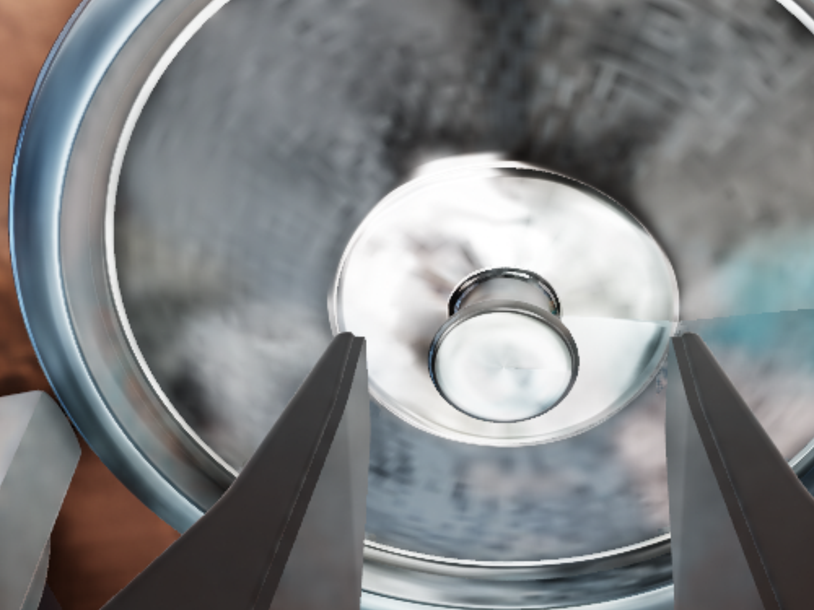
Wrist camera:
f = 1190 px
Prompt: What vertical jog, in the gripper's own frame, puts the fingertips in line with point column 217, row 404? Measure in meters. Return JSON. Use signs: + is up.
Response: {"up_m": -0.008}

Prompt: Distance of point column 217, row 404 from the lens? Measure in meters. Return JSON.
Response: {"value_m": 0.131}

Prompt: Need the left-right offset of point column 217, row 404 wrt the fingertips. Measure in meters. Return JSON. Use signs: + is right.
Response: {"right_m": -0.033}

